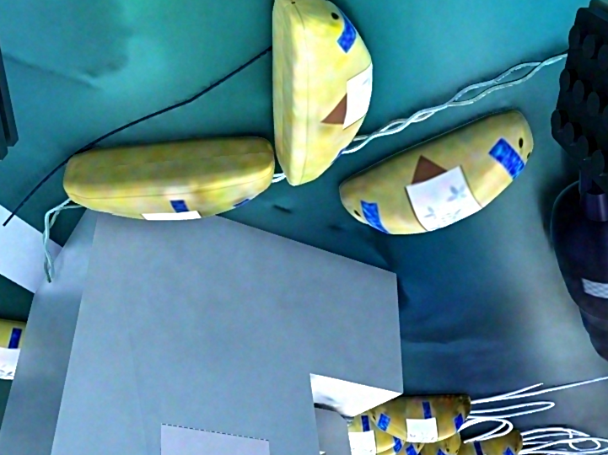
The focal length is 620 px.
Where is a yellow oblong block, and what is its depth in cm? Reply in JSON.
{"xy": [391, 416], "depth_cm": 53.8}
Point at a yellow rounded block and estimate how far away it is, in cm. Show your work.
Location: (138, 170)
Endpoints: (64, 188), (273, 172)
Apparent span = sqrt((273 - 64)**2 + (188 - 172)**2) = 210 px
Real span ~ 9.0 cm
Depth = focal length * real span / apparent span = 620 * 9.0 / 210 = 26.6 cm
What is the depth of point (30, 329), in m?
0.355
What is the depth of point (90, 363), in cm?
25.1
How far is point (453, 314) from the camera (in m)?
0.431
